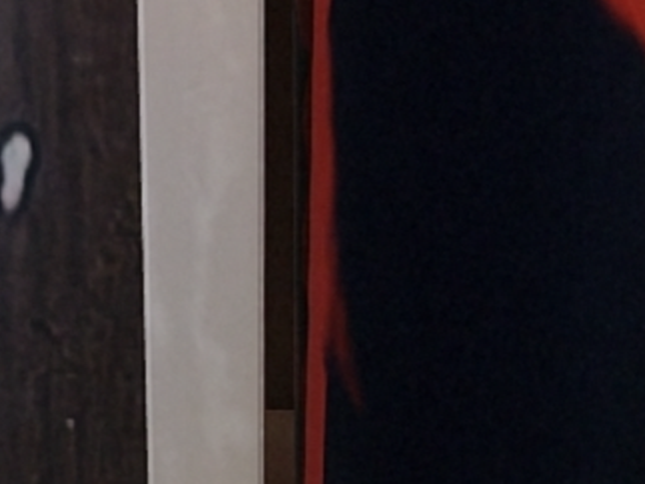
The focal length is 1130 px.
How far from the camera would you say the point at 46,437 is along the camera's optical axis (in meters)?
0.14

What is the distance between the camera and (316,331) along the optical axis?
0.206 feet

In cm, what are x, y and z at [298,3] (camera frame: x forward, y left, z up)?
(6.6, 0.1, 1.4)

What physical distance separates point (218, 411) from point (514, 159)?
0.02 meters

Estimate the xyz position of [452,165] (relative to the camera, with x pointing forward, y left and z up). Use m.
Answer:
(0.051, -0.006, 0.003)

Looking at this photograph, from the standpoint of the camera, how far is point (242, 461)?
62mm

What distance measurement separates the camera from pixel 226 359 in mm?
61

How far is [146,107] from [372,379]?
0.059 feet

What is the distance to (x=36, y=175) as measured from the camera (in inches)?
5.36

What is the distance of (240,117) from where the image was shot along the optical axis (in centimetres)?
5.9

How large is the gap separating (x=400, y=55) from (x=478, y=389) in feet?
0.05

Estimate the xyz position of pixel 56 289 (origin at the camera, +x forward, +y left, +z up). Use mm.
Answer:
(139, 33, -6)

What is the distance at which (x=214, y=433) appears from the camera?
6.1 centimetres

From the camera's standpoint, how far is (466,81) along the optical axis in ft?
0.17

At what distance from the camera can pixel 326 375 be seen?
6.1cm
